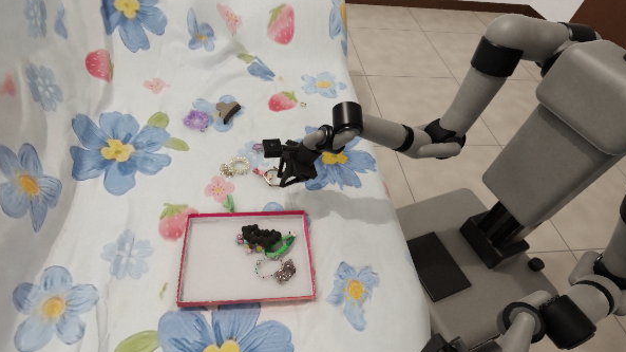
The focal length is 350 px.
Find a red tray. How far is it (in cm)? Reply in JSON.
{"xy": [214, 242], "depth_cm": 83.1}
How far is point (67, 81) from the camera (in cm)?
89.6
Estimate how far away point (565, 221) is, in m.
1.538
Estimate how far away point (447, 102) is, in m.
2.046
